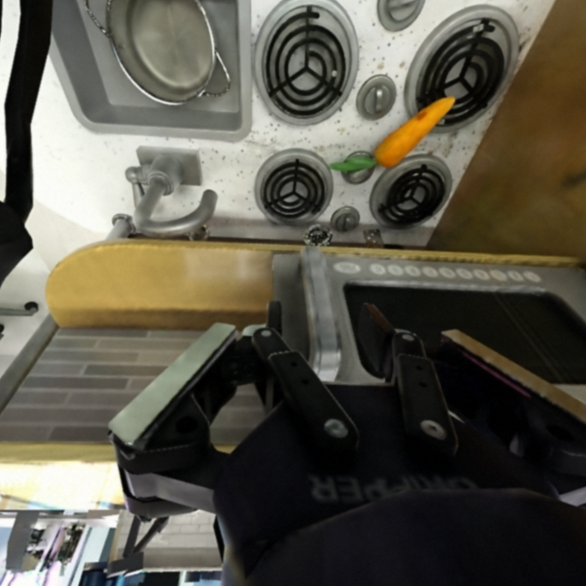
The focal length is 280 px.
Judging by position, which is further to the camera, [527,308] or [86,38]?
[86,38]

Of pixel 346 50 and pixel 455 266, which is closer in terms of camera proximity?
pixel 455 266

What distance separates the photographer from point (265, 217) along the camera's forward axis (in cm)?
51.1

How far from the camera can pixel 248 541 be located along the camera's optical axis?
53mm

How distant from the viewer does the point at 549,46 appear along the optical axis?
33.6 cm

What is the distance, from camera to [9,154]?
64mm

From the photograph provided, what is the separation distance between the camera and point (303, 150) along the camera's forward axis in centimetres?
42.8

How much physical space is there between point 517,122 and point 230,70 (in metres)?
0.402

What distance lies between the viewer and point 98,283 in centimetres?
28.4

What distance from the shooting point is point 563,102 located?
0.319 m

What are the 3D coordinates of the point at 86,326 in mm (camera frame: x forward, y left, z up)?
(335, 258, -42)

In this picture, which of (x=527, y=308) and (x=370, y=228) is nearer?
(x=527, y=308)

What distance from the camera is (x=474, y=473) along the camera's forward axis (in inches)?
2.76

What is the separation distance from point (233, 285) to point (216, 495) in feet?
0.799

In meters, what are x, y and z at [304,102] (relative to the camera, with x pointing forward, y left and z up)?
(0.370, -0.014, 0.257)

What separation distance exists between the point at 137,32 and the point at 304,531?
55.6 centimetres

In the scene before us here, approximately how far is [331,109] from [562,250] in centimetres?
32.4

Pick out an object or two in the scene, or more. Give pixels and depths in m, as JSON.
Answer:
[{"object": "tap spout", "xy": [142, 210], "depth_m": 0.325}, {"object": "toy carrot", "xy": [404, 134], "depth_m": 0.388}, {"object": "hob knob", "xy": [372, 105], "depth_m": 0.385}, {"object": "silver pot", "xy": [155, 53], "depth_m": 0.385}, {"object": "tap lever", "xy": [137, 177], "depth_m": 0.394}]
